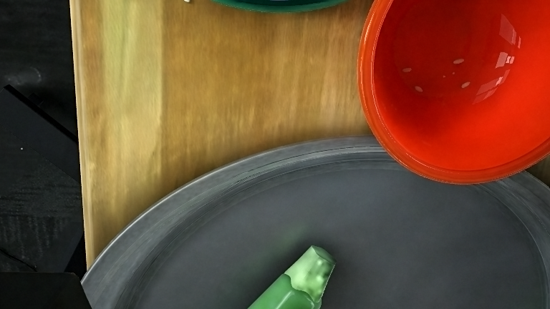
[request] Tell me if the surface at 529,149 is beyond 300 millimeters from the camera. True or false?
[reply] false
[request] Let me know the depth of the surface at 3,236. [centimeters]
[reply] Depth: 105.7 centimeters.
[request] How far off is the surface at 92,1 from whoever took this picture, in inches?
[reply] Roughly 8.0 inches.
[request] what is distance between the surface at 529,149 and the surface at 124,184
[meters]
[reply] approx 0.200 meters
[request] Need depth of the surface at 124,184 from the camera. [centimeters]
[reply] Looks like 23.8 centimeters.
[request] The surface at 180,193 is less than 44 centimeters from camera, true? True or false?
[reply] true
